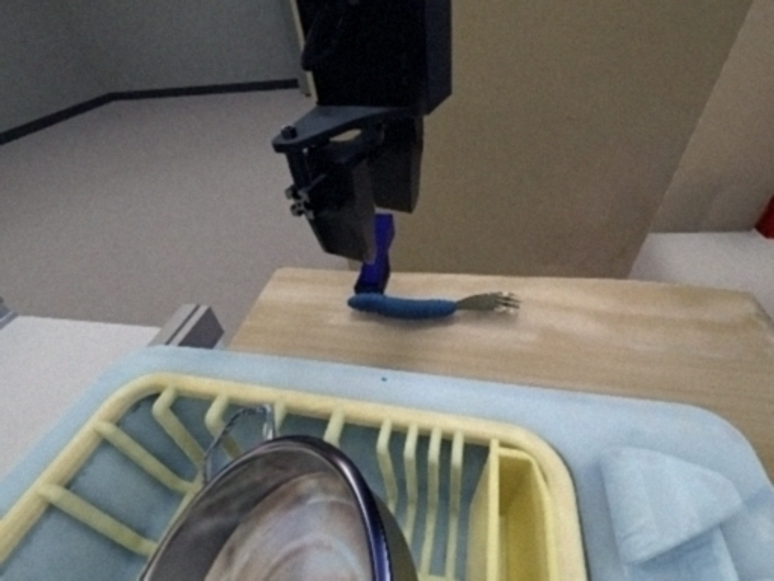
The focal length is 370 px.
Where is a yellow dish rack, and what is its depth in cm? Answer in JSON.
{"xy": [517, 475], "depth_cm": 13.0}
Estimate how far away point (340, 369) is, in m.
0.167
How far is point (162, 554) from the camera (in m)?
0.125
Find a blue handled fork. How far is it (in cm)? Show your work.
Pixel: (363, 303)
Opposite edges: (349, 306), (519, 306)
Apparent size = 519 - 349 = 170 px
True size ≈ 13.3 cm
Distance = focal length × true size / apparent size = 370 × 13.3 / 170 = 28.9 cm
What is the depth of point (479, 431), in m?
0.132
